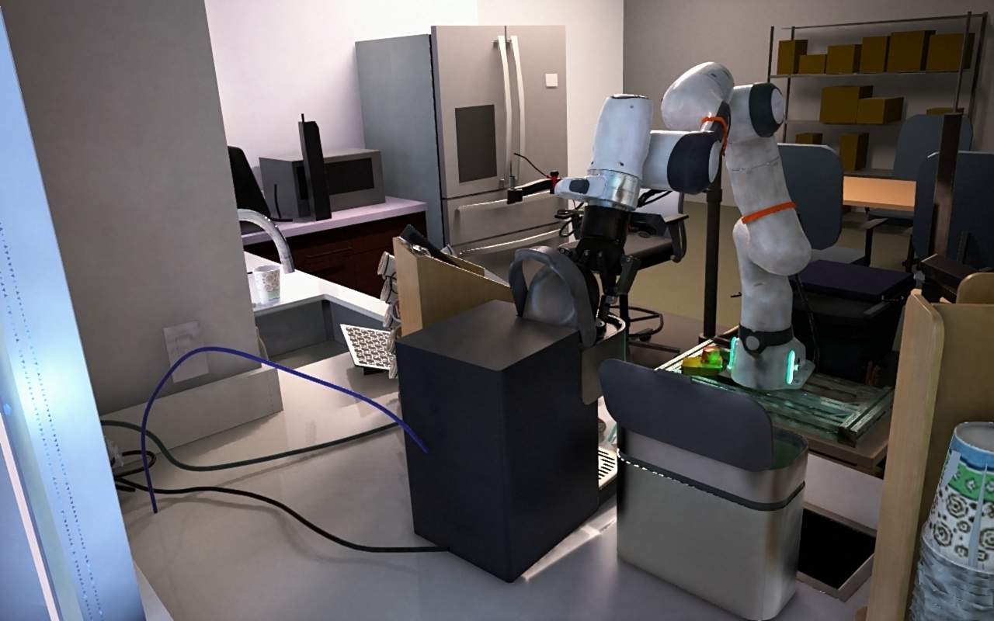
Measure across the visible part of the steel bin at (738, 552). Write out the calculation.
True size ≈ 24.2 cm
Edges: (616, 483), (803, 500)
Size in the image = √((803 − 616)² + (500 − 483)²) = 188 px
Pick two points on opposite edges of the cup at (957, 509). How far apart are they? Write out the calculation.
True size ≈ 12.4 cm
Edges: (957, 425), (957, 565)
Size in the image = 565 − 425 = 140 px
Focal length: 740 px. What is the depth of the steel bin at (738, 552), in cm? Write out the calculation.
Depth = focal length × true size ÷ size in the image = 740 × 24.2 ÷ 188 = 95.3 cm
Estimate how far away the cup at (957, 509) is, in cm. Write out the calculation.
Depth = focal length × true size ÷ size in the image = 740 × 12.4 ÷ 140 = 65.5 cm
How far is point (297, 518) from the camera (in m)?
1.171
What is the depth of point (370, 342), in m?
1.847
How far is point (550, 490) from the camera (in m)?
1.070
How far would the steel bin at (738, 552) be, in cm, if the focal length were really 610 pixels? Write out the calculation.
Depth = focal length × true size ÷ size in the image = 610 × 24.2 ÷ 188 = 78.5 cm
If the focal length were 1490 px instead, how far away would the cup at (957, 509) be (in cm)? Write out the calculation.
Depth = focal length × true size ÷ size in the image = 1490 × 12.4 ÷ 140 = 132.0 cm
